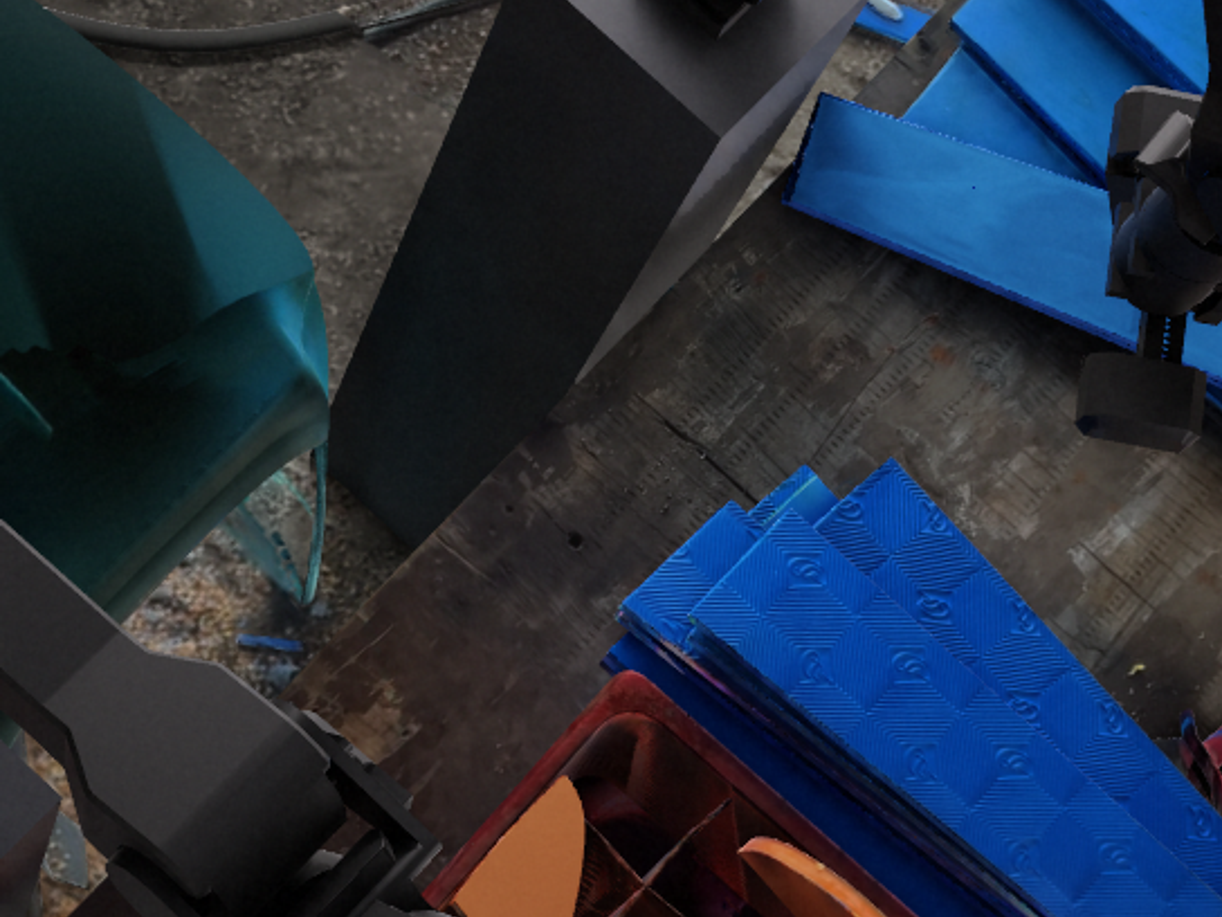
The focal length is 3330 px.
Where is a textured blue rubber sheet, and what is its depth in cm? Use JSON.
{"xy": [926, 695], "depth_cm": 162.1}
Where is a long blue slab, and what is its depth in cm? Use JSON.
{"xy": [967, 207], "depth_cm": 185.1}
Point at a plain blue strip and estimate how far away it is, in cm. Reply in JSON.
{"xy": [1056, 48], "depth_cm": 190.2}
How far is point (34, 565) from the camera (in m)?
1.073
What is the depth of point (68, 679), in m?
1.059
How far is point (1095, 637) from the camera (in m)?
1.814
